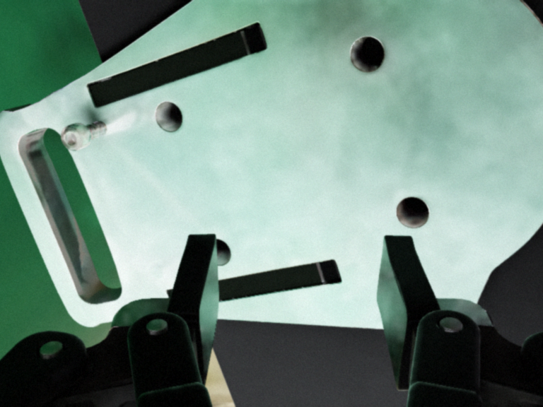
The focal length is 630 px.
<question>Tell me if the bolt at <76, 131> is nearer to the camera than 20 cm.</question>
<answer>Nope</answer>
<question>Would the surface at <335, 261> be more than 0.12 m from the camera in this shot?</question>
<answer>Yep</answer>
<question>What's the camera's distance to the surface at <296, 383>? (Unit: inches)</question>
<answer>Around 13.8 in</answer>
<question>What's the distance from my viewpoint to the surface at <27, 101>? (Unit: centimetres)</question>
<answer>Around 40.3 cm</answer>
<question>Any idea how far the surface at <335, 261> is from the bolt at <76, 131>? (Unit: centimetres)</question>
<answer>Around 13.4 cm</answer>
